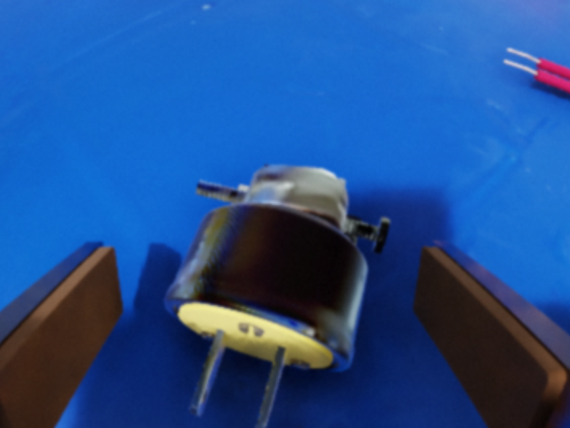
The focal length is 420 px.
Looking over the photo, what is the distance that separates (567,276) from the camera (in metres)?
0.109

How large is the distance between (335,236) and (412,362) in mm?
44

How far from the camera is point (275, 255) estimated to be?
68 millimetres

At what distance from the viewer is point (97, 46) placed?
15.0 cm

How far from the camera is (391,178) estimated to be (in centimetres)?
12.1

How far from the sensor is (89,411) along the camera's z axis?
84 millimetres

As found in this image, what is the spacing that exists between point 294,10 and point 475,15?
89mm

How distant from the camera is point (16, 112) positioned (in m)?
0.132

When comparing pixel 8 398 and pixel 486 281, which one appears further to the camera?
pixel 486 281

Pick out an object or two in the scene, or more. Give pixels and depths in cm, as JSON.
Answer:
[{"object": "black plug", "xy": [262, 283], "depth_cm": 6.5}]

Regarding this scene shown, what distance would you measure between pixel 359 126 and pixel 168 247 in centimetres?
7.0

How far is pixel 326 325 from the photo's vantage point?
0.217ft

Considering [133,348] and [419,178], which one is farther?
[419,178]

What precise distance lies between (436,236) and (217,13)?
4.86 inches

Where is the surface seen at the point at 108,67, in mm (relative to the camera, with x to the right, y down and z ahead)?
(-65, -57, 143)

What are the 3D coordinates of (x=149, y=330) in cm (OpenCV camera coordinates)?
(-3.3, 2.8, 9.5)

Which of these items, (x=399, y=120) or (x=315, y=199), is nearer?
(x=315, y=199)

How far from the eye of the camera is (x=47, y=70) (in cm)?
14.3
